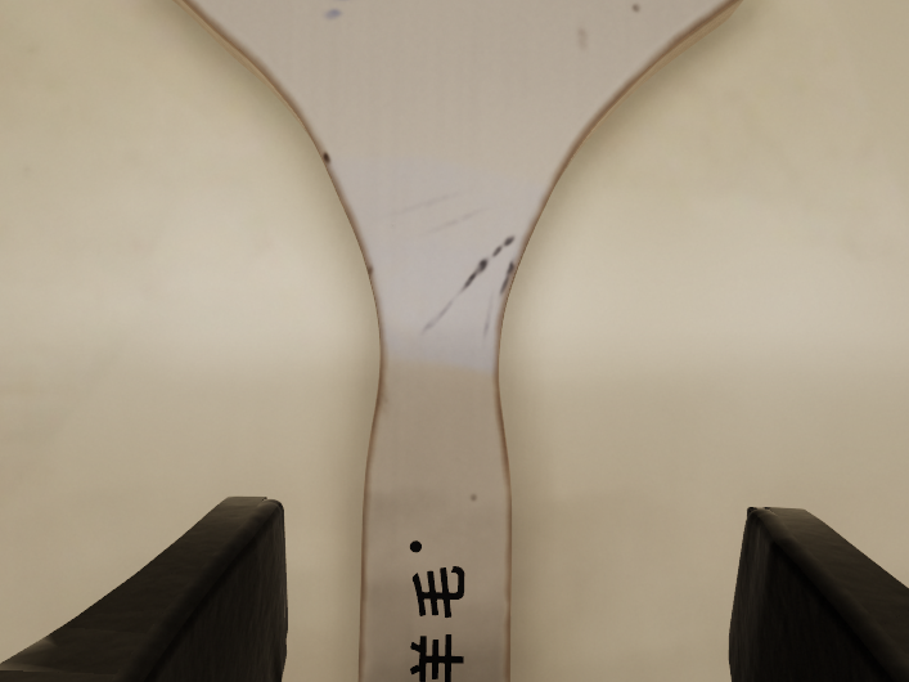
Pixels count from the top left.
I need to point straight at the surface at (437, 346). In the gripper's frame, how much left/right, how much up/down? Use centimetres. Left by 1.0 centimetres, up by 1.1 centimetres.
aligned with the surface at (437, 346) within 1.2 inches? Yes.
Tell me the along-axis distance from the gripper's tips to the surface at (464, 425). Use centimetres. 3.7 centimetres.
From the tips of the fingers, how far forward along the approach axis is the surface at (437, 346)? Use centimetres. 4.2 centimetres.
